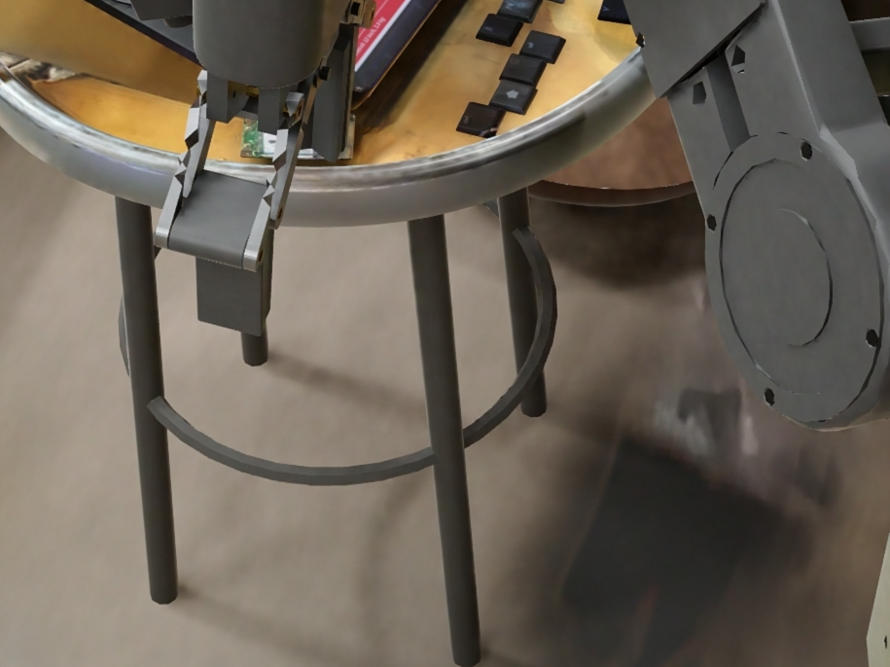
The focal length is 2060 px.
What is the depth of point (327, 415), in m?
1.487
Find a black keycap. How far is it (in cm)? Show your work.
Pixel: (503, 26)
Edge pixels: (481, 25), (518, 34)
Apparent size = √((518 − 481)² + (34 − 25)²) = 38 px
Physical size ≈ 1.8 cm
Depth = focal length × physical size ÷ apparent size = 2060 × 1.8 ÷ 38 = 97.6 cm
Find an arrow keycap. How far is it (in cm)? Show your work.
Pixel: (516, 99)
Edge pixels: (495, 90), (531, 103)
Apparent size = √((531 − 495)² + (103 − 90)²) = 38 px
Physical size ≈ 1.7 cm
Depth = focal length × physical size ÷ apparent size = 2060 × 1.7 ÷ 38 = 92.2 cm
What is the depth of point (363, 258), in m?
1.588
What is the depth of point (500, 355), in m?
1.518
